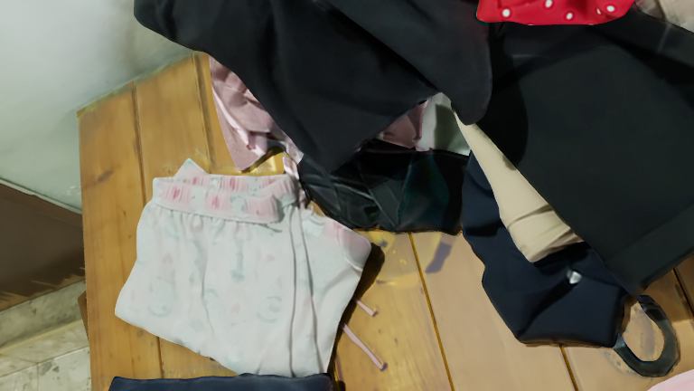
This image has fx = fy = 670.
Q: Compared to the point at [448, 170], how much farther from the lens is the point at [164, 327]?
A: 9.8 cm
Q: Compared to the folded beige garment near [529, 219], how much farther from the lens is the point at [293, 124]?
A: 8.4 cm
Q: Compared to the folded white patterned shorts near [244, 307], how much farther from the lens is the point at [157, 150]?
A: 15.8 cm
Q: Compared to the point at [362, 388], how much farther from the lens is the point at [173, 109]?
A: 20.7 cm
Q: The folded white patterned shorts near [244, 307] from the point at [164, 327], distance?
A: 10.8 cm
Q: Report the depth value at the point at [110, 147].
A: 83.3 cm
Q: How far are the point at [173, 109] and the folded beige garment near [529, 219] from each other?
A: 48.1 cm
